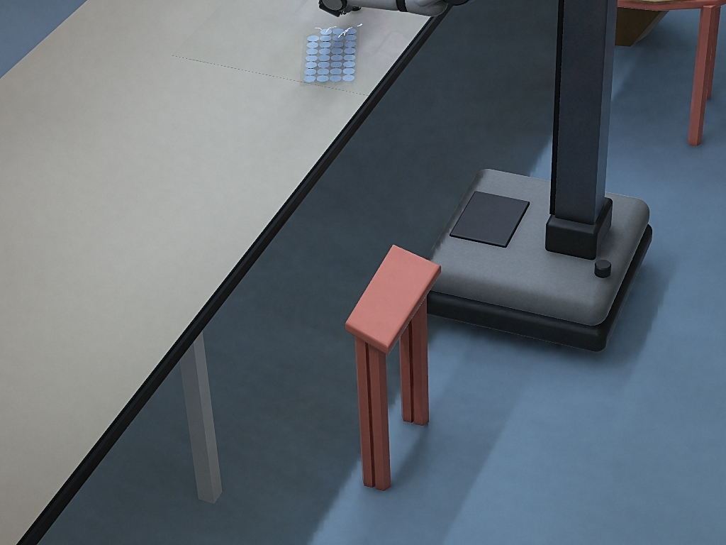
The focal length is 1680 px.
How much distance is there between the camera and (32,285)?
3.23 m

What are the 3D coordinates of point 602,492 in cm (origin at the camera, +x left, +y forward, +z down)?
(-53.7, 377.3, 49.2)

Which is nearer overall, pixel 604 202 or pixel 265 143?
pixel 265 143

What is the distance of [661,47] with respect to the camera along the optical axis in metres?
5.27

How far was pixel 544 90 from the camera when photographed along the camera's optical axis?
509.3 centimetres

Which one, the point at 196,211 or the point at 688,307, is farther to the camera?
the point at 688,307

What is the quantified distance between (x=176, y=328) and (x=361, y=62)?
98.5cm

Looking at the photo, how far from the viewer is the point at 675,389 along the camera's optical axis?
4031mm

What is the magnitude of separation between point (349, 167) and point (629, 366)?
1.12 metres

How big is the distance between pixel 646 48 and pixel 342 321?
1.59 meters

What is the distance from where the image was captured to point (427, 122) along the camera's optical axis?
4978 mm

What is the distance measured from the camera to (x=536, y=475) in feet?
12.53

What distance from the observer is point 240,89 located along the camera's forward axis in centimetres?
376.1

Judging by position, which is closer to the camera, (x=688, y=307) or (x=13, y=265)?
(x=13, y=265)

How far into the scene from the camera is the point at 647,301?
14.085 feet

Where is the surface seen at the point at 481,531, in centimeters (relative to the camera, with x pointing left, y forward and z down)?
(-25.9, 369.4, 56.7)

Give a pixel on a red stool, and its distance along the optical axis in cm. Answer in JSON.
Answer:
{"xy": [388, 306], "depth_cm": 357.4}

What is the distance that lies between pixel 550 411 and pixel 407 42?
931mm
